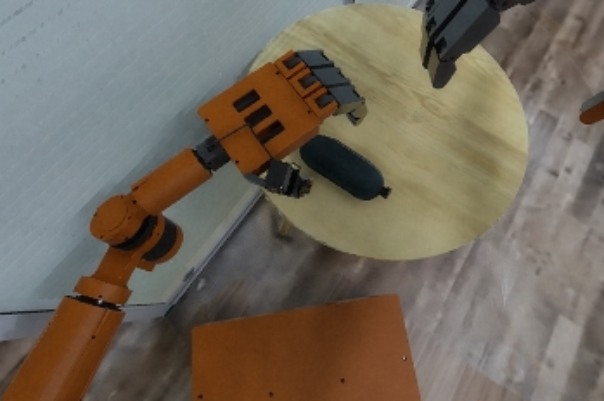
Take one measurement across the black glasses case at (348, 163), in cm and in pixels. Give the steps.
Real size: about 6.9 cm
Edge pixels: (335, 184), (356, 152)
Apparent size = sqrt((356 - 335)^2 + (184 - 152)^2) = 38 px
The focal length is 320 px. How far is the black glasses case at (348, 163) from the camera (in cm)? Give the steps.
Depth = focal length * real size / apparent size = 320 * 6.9 / 38 = 58.1 cm
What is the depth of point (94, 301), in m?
0.39
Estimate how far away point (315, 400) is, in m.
0.83
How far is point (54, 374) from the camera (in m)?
0.34
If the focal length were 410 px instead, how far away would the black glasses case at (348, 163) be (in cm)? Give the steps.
Depth = focal length * real size / apparent size = 410 * 6.9 / 38 = 74.4 cm
